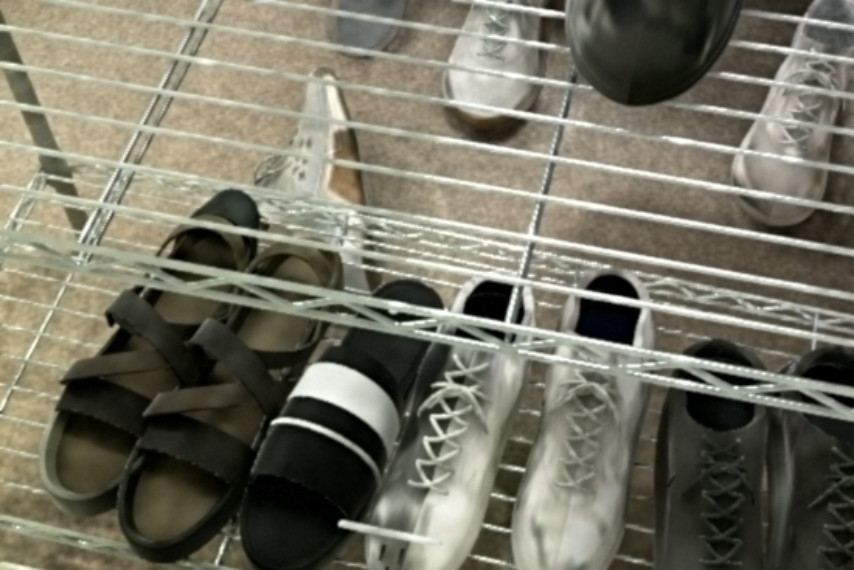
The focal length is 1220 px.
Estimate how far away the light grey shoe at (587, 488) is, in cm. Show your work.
Real span ≈ 9.4 cm
Edge pixels: (523, 476), (630, 497)
Apparent span = sqrt((630 - 523)^2 + (497 - 476)^2) = 109 px
Distance = focal length * real span / apparent span = 1220 * 9.4 / 109 = 105.2 cm
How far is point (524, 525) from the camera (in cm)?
101.0
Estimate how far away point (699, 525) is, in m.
0.987
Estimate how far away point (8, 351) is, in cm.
131.9
